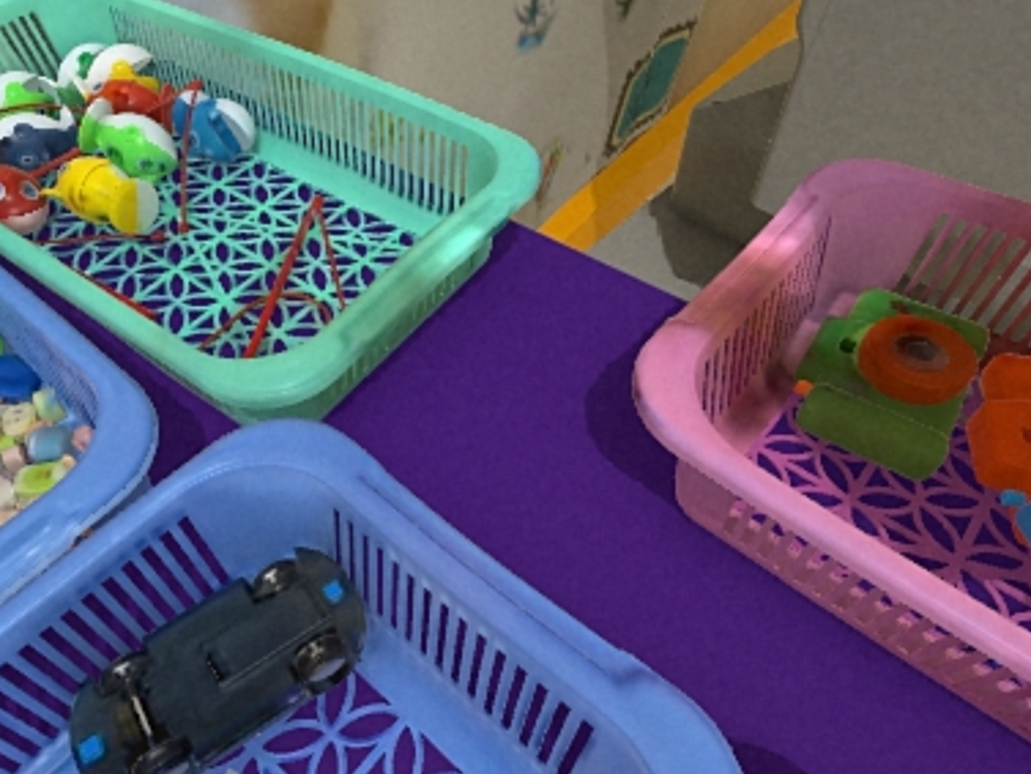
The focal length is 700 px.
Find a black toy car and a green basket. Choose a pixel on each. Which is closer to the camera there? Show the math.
Black toy car: pixel (129, 737), depth ≈ 15.0 cm
Green basket: pixel (329, 359), depth ≈ 17.5 cm
Comparison: 15.0 < 17.5
Answer: black toy car
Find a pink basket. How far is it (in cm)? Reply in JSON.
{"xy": [873, 244], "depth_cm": 22.2}
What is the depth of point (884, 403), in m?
0.194
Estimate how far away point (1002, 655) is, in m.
0.125
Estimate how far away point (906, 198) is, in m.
0.209
